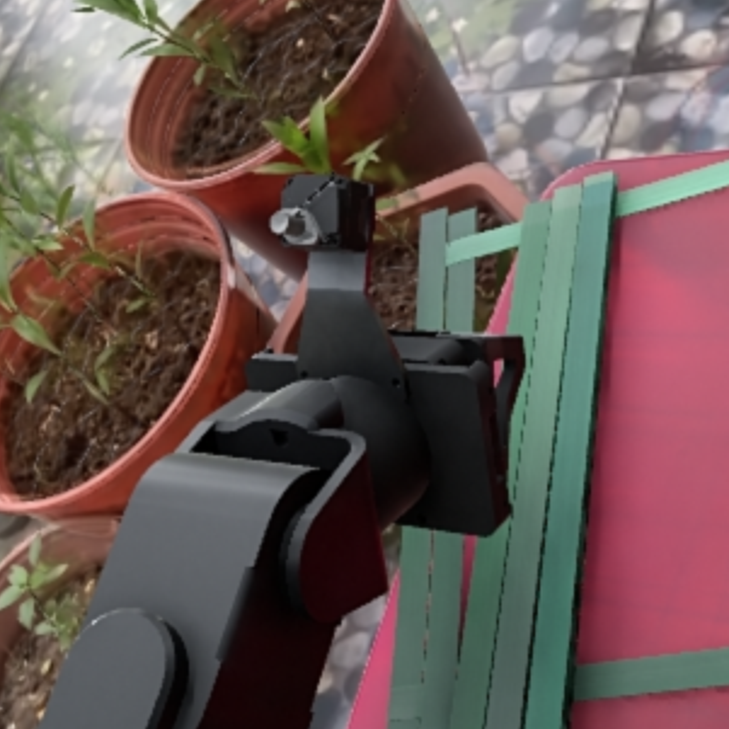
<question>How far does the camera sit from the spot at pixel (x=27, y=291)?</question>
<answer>The camera sees the spot at pixel (x=27, y=291) at a depth of 1.45 m.</answer>
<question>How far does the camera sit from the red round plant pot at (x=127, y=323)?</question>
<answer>The camera sees the red round plant pot at (x=127, y=323) at a depth of 1.40 m.</answer>
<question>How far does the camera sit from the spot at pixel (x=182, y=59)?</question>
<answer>The camera sees the spot at pixel (x=182, y=59) at a depth of 1.52 m.</answer>
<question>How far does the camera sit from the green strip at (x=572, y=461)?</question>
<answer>The camera sees the green strip at (x=572, y=461) at a depth of 0.62 m.</answer>
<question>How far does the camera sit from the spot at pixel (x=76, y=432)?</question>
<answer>The camera sees the spot at pixel (x=76, y=432) at a depth of 1.35 m.</answer>
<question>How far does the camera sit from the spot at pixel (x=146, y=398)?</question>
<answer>The camera sees the spot at pixel (x=146, y=398) at a depth of 1.32 m.</answer>
